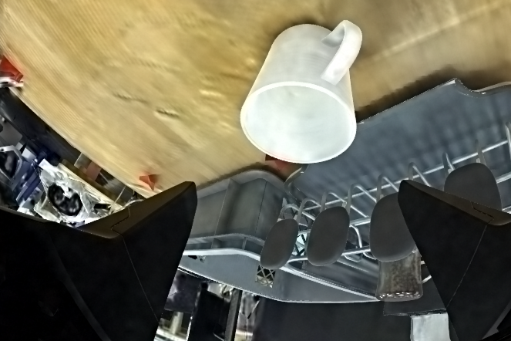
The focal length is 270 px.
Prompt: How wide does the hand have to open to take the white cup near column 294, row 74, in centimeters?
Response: about 6.0 centimeters

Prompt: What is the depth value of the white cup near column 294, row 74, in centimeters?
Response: about 14.7 centimeters

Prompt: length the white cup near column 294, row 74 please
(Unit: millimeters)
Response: about 102 millimeters

